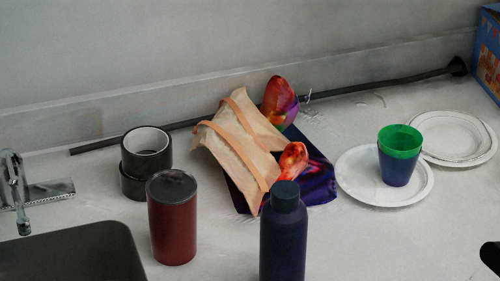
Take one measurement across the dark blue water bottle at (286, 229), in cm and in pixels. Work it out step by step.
Actual size ≈ 7.2 cm
Edge pixels: (259, 229), (307, 230)
Apparent size = √((307 - 259)² + (230 - 229)²) = 48 px
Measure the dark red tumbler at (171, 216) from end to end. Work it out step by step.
Actual size ≈ 16.3 cm
Edge pixels: (171, 169), (171, 266)
Apparent size = 266 - 169 = 97 px
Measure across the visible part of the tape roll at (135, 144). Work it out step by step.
Actual size ≈ 8.9 cm
Edge pixels: (121, 153), (172, 151)
Apparent size = √((172 - 121)² + (153 - 151)²) = 51 px
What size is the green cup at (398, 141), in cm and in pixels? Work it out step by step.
Actual size ≈ 8.1 cm
Edge pixels: (378, 141), (423, 141)
Apparent size = 423 - 378 = 45 px
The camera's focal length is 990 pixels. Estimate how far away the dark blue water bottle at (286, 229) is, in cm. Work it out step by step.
Depth = focal length × actual size / apparent size = 990 × 7.2 / 48 = 148.5 cm
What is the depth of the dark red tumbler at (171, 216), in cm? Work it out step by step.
Depth = focal length × actual size / apparent size = 990 × 16.3 / 97 = 166.4 cm
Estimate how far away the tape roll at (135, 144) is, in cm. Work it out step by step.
Depth = focal length × actual size / apparent size = 990 × 8.9 / 51 = 172.8 cm
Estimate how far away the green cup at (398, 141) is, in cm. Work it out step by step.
Depth = focal length × actual size / apparent size = 990 × 8.1 / 45 = 178.2 cm
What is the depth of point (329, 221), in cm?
172.7
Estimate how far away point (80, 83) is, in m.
1.824
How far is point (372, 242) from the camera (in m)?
1.687
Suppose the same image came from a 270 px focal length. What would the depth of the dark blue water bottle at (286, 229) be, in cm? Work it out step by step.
Depth = focal length × actual size / apparent size = 270 × 7.2 / 48 = 40.5 cm
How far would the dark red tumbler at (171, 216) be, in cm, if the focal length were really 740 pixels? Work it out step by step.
Depth = focal length × actual size / apparent size = 740 × 16.3 / 97 = 124.4 cm
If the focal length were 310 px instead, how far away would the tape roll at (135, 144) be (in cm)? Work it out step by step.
Depth = focal length × actual size / apparent size = 310 × 8.9 / 51 = 54.1 cm
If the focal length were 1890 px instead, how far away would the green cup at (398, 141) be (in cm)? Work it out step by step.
Depth = focal length × actual size / apparent size = 1890 × 8.1 / 45 = 340.2 cm
